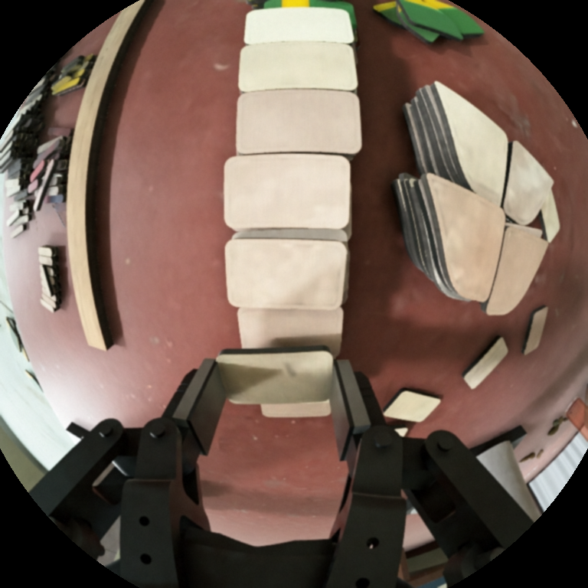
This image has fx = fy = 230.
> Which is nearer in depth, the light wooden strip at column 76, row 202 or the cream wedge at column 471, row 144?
cream wedge
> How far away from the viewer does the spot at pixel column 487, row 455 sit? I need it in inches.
6.6
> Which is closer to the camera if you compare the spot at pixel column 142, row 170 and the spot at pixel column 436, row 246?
spot at pixel column 436, row 246
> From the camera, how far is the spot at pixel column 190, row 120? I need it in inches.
3.6
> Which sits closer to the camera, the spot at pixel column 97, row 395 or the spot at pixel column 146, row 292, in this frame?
spot at pixel column 146, row 292
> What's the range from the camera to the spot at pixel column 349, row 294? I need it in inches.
4.9
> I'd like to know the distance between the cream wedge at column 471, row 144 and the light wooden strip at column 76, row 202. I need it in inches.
8.6
